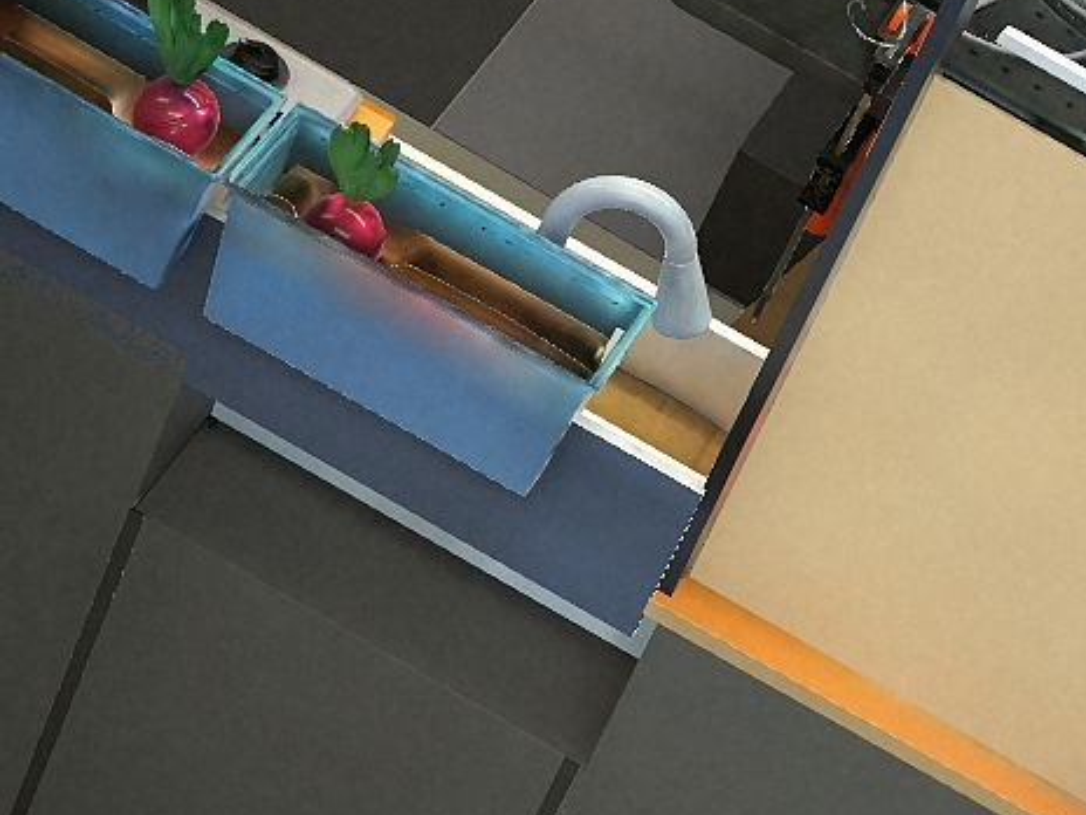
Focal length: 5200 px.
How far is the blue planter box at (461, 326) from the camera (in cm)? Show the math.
True size: about 25.2 cm
Endpoints: (231, 196), (589, 398)
Size in pixels = sqrt((589 - 231)^2 + (398 - 196)^2) = 411 px
Distance = focal length * true size / size in pixels = 5200 * 25.2 / 411 = 318.8 cm
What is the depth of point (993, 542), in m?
3.213
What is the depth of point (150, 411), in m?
3.360
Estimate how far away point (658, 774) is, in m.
3.383
